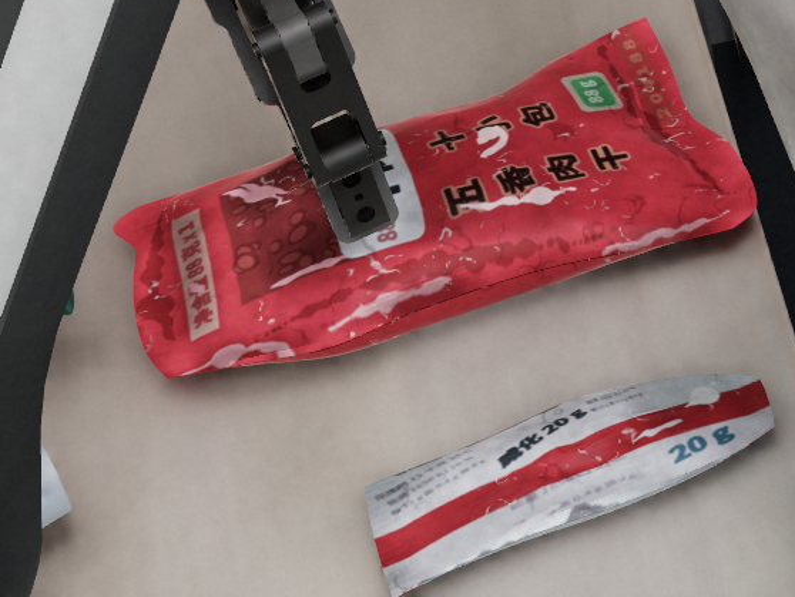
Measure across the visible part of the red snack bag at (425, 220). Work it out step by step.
Real size ≈ 23.2 cm
Edges: (138, 328), (695, 120)
Apparent size = √((695 − 138)² + (328 − 120)²) = 595 px
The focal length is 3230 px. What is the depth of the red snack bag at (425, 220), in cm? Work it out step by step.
Depth = focal length × real size / apparent size = 3230 × 23.2 / 595 = 125.9 cm
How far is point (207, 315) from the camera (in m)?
1.24
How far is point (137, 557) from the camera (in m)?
1.18
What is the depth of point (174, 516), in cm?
118.7
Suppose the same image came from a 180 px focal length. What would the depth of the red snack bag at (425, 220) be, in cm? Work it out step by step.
Depth = focal length × real size / apparent size = 180 × 23.2 / 595 = 7.0 cm
